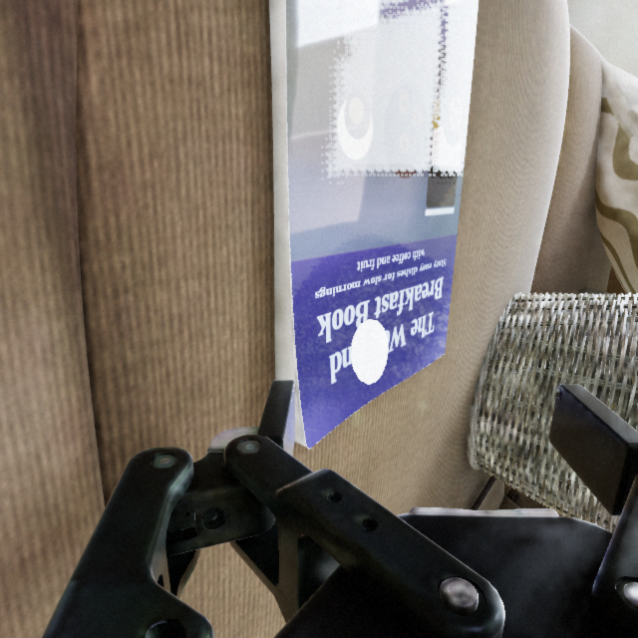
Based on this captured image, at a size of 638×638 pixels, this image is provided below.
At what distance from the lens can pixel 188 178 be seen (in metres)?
0.15

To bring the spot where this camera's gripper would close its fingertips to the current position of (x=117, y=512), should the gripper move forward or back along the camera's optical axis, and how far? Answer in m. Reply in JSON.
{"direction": "back", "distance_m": 0.080}

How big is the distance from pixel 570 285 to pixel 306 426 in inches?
22.91

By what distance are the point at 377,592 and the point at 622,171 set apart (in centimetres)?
67.3

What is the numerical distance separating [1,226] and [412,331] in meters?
0.20

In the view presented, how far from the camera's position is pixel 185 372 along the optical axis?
0.558 ft

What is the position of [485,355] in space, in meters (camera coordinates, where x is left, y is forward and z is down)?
(-0.149, 0.416, 0.032)

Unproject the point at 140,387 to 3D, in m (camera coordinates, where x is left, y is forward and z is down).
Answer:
(0.061, 0.160, 0.023)

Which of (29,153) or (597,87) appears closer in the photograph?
(29,153)

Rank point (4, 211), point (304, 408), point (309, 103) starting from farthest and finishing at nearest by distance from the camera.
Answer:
point (304, 408) > point (309, 103) > point (4, 211)

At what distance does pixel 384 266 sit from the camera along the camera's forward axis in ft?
0.76

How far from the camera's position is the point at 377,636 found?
66mm

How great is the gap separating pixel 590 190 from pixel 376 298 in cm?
53.5

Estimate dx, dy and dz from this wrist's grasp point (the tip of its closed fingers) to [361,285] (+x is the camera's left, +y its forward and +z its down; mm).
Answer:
(15, 54, -42)

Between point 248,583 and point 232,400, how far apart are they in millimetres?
100

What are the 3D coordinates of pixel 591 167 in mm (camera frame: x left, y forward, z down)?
(-352, 603, -195)

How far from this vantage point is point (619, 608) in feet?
0.21

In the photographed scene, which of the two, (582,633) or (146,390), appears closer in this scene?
(582,633)

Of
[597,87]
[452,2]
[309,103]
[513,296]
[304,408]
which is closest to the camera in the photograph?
[309,103]

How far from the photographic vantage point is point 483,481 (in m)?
0.53

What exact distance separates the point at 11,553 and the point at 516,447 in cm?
37.1

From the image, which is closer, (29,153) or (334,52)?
(29,153)

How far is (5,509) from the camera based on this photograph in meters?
0.13

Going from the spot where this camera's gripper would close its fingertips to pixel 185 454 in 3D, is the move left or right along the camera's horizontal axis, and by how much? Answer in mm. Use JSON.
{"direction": "left", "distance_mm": 65}

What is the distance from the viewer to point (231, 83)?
159 mm

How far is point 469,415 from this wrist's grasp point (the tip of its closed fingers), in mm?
281

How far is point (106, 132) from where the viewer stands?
0.14 metres
